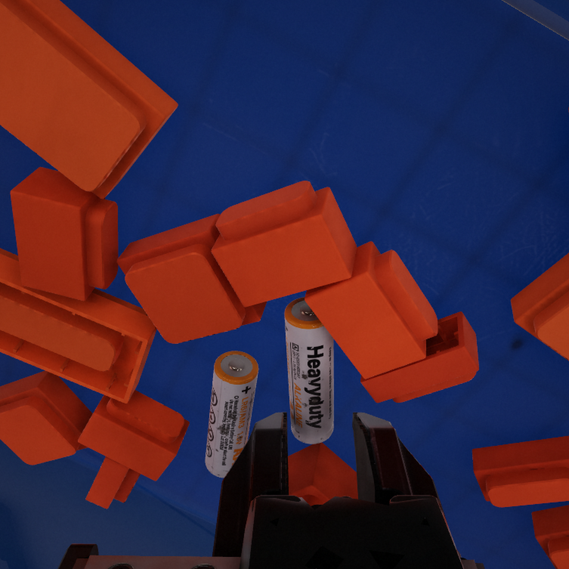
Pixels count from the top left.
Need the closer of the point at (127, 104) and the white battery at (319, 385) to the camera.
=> the point at (127, 104)
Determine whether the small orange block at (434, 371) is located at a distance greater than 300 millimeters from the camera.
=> no
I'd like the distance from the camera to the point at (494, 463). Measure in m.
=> 0.193 meters
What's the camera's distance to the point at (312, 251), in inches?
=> 5.9 inches
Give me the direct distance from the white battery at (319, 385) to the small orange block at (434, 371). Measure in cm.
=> 3.4 centimeters
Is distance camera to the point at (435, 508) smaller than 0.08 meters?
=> no
